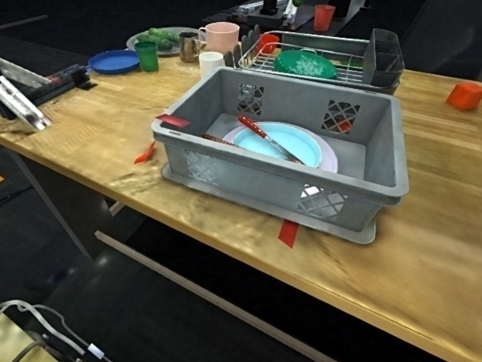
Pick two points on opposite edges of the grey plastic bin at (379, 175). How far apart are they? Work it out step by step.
Physical size: about 39.9 cm
Opposite edges: (174, 103), (407, 180)
Apparent size = sqrt((407 - 174)^2 + (180 - 103)^2) = 245 px
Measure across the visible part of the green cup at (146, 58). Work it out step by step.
Physical size: about 10.2 cm
Opposite edges: (145, 41), (147, 71)
Apparent size = sqrt((147 - 145)^2 + (71 - 41)^2) = 30 px
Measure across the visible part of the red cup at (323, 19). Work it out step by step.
Physical size: about 10.7 cm
Opposite edges: (323, 30), (325, 4)
Apparent size = sqrt((325 - 323)^2 + (30 - 4)^2) = 26 px
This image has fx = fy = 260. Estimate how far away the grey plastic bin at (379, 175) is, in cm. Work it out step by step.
Distance from the camera = focal length * physical size / apparent size = 260 * 39.9 / 245 = 42.3 cm
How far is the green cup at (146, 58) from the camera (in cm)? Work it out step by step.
Distance from the camera = focal length * physical size / apparent size = 260 * 10.2 / 30 = 88.4 cm
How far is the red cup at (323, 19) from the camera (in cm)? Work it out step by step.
Distance from the camera = focal length * physical size / apparent size = 260 * 10.7 / 26 = 107.0 cm
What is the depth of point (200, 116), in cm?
58.3
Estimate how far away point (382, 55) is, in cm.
58.8
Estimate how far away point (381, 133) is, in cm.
49.5
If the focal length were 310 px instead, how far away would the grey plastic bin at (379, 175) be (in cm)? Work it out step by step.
Distance from the camera = focal length * physical size / apparent size = 310 * 39.9 / 245 = 50.5 cm
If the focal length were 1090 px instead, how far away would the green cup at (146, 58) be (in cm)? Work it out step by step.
Distance from the camera = focal length * physical size / apparent size = 1090 * 10.2 / 30 = 370.6 cm
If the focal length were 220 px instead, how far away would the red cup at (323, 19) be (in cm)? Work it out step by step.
Distance from the camera = focal length * physical size / apparent size = 220 * 10.7 / 26 = 90.5 cm
